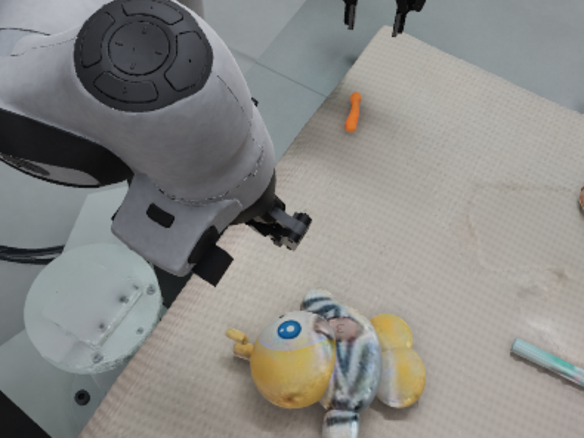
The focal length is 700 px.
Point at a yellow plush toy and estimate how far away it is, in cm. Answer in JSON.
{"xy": [303, 354], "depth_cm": 74.1}
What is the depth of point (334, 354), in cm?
76.3
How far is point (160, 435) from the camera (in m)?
0.776
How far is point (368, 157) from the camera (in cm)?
100.8
